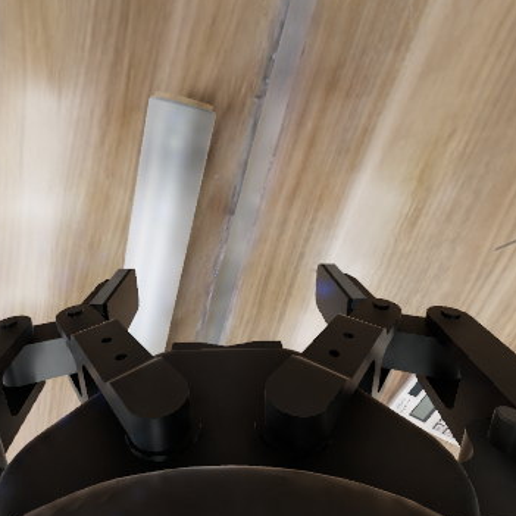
Want to know: the spot at (343, 116) or the plastic wrap roll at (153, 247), nearer the gripper tips?
plastic wrap roll
Euclidean distance, fingertips → the spot at (318, 143), in cm? No need to be exact. Just the number.
14
tcp to the spot at (387, 93) along the approach axis, how far
Answer in cm. No need to be exact. Just the number.
9
Is the gripper currently to the right of the spot at (387, 93), so that it must move left? Yes or no?
No
